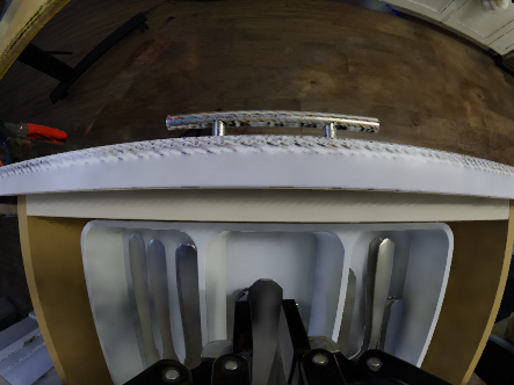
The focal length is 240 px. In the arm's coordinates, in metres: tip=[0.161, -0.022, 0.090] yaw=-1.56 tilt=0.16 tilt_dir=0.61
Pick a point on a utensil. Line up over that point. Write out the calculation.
Utensil: at (168, 349)
Spot straight below the gripper: (263, 267)
Gap right in the picture ≈ -0.092 m
Gap up in the picture ≈ -0.094 m
Picture right, in the arm's axes = (cos(yaw), sin(yaw)) = (cos(-1.56), sin(-1.56)) = (0.011, -1.000)
Picture up, in the arm's axes = (-sin(yaw), cos(yaw)) = (1.000, 0.011)
Move = gap right × picture right + gap up × picture up = -0.092 × (0.011, -1.000) + (-0.094) × (1.000, 0.011) = (-0.095, 0.091) m
Goal = tip + move = (0.161, -0.022) + (-0.095, 0.091) = (0.066, 0.069) m
Length of the move = √((-0.095)² + 0.091²) = 0.132 m
Lined up before moving (within 0.02 m)? 0.132 ≥ 0.02, so no
